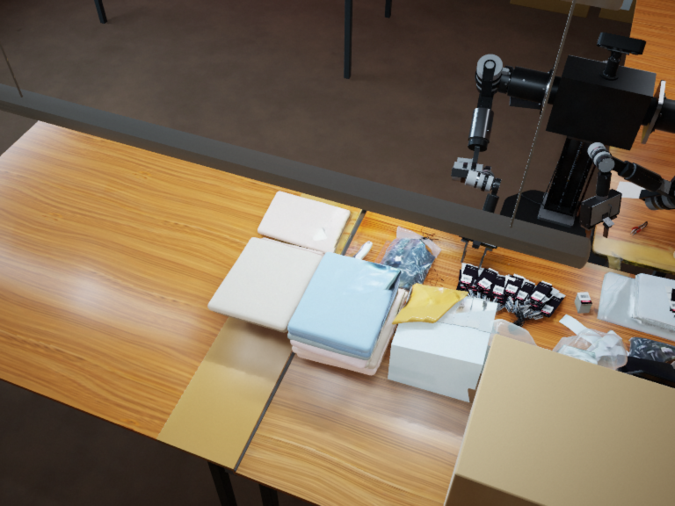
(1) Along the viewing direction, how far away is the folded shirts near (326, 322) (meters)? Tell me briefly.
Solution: The depth is 2.04 metres.
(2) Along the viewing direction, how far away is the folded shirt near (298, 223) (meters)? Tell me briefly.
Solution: The depth is 2.60 metres.
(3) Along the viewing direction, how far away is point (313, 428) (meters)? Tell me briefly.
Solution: The depth is 2.07 metres.
